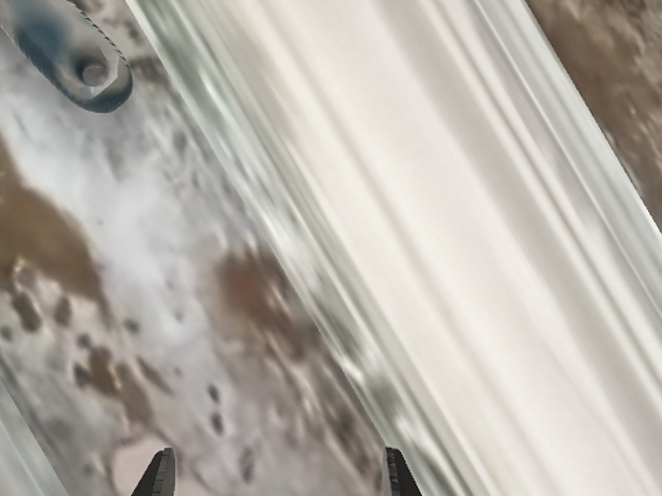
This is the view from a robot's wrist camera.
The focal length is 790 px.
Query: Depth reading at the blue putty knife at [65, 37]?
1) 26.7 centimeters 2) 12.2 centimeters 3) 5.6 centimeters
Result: 1
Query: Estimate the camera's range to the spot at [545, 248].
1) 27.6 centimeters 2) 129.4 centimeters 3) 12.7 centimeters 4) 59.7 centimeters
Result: 1
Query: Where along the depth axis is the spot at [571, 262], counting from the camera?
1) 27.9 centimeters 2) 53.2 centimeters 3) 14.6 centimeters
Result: 1
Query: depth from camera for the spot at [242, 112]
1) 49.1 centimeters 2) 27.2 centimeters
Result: 2
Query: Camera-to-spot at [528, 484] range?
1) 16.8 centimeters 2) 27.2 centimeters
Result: 2
